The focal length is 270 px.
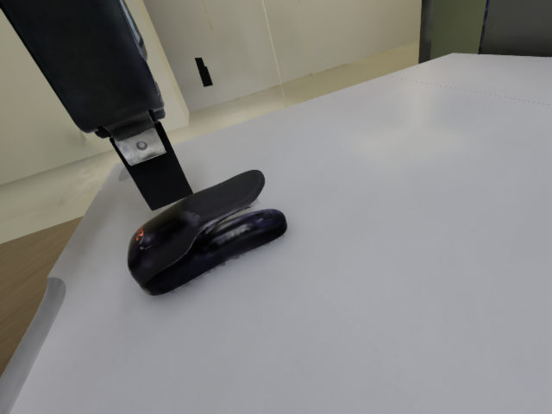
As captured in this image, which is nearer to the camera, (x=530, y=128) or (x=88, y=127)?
(x=88, y=127)

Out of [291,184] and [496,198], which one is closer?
[496,198]

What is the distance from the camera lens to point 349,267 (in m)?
0.200

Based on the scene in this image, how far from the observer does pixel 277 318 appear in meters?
0.180

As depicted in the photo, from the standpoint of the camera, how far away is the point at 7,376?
198 millimetres

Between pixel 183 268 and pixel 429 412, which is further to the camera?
pixel 183 268

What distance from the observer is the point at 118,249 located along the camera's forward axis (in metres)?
0.291

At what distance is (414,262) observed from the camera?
0.190m

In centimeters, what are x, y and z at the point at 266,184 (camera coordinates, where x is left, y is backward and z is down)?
(1.1, -32.9, -2.8)

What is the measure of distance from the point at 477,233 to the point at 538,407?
0.110m

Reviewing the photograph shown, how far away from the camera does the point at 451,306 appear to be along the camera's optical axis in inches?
6.29

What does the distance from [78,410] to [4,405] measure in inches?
2.39

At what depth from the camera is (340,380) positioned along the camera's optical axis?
0.142 m

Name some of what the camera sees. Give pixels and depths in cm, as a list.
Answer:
- black stapler (190, 250): 22.1 cm

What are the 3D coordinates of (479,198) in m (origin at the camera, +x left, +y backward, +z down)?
(-0.168, -0.225, -0.007)

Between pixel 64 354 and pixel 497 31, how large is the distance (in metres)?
0.780

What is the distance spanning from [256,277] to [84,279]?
17.6 centimetres

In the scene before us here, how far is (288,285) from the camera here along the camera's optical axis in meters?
0.200
